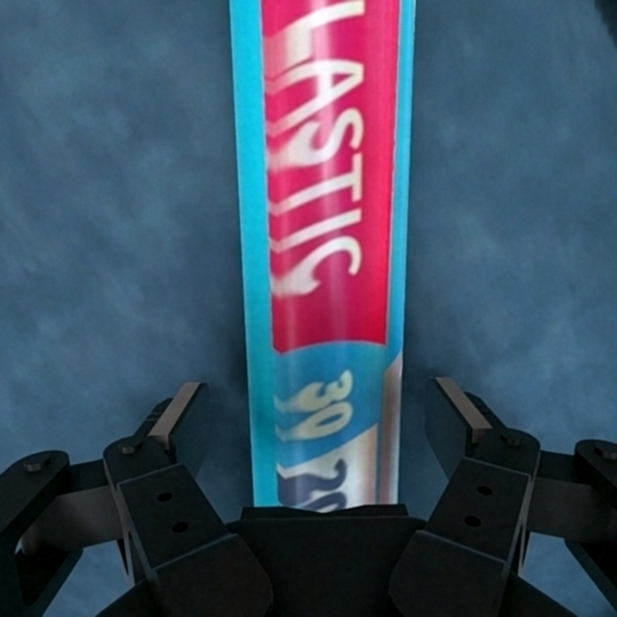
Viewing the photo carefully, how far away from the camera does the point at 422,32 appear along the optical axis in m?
0.135

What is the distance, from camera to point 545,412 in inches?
6.44

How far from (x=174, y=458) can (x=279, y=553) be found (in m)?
0.050

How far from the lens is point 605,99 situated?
13.9 cm

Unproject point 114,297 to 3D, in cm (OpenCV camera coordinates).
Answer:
(-6.7, -0.4, 15.4)

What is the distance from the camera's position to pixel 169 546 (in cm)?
6.7

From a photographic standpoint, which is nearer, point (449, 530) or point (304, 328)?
point (449, 530)

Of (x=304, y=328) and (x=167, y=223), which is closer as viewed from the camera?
(x=304, y=328)

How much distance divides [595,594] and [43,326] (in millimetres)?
238

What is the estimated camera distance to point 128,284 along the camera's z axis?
0.153 metres

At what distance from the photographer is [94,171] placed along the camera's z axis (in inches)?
5.69

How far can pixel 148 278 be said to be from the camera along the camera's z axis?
0.153 meters

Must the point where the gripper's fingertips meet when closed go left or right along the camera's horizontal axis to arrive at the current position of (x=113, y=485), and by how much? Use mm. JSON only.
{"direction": "left", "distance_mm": 42}

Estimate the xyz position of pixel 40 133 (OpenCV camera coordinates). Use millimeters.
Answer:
(-85, -55, 142)

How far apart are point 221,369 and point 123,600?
0.319 feet

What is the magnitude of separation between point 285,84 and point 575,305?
0.400ft

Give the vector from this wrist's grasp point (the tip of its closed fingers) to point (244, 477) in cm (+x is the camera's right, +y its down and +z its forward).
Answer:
(-2.7, 3.2, 1.9)

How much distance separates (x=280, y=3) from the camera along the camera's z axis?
0.310 feet

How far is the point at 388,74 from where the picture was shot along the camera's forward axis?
10.0 cm

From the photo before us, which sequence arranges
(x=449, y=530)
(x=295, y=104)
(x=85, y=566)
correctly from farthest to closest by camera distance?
(x=85, y=566), (x=295, y=104), (x=449, y=530)

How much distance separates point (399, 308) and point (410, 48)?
63mm

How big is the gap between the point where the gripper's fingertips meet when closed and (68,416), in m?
0.092

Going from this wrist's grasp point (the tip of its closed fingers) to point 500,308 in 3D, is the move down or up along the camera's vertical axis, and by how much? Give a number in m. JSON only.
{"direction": "up", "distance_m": 0.033}

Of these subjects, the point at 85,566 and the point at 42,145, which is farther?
the point at 85,566

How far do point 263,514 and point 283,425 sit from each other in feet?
0.117

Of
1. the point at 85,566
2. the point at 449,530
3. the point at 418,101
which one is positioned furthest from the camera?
the point at 85,566

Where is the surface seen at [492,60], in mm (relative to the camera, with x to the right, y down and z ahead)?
(56, -76, 137)
